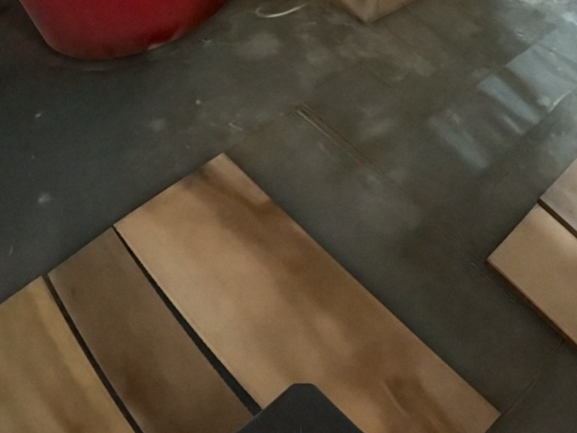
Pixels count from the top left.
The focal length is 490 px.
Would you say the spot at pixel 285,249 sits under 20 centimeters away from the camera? No.
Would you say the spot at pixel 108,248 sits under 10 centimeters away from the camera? No.
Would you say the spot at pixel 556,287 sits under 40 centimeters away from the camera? Yes.
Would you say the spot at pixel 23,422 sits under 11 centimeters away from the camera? No.
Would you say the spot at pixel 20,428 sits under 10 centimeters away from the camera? No.
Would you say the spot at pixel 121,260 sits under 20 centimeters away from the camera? No.
